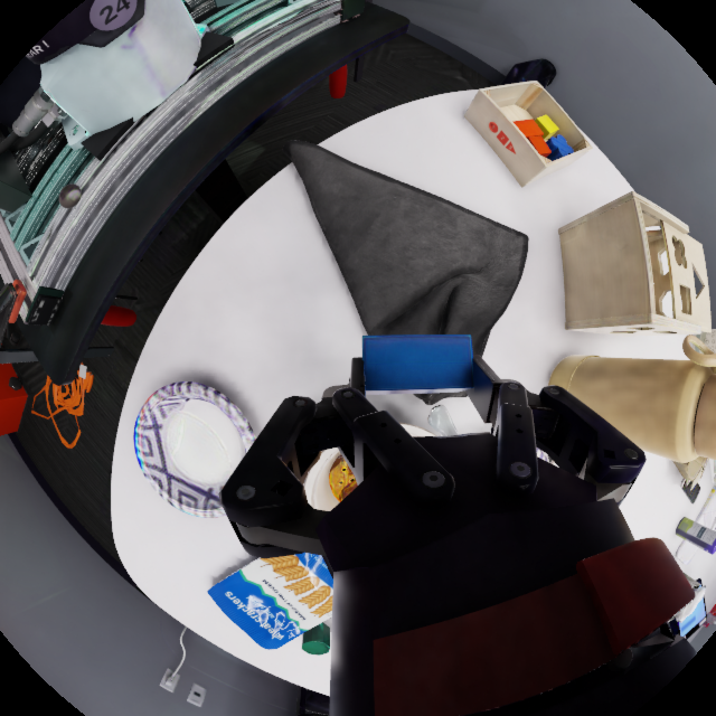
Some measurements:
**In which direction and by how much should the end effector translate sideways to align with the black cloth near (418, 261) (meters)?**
0.033 metres to the right.

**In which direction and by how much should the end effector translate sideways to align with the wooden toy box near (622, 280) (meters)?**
0.243 metres to the right.

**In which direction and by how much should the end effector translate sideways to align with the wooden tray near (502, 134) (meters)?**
0.150 metres to the right.

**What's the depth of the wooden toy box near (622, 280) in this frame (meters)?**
0.232 metres.

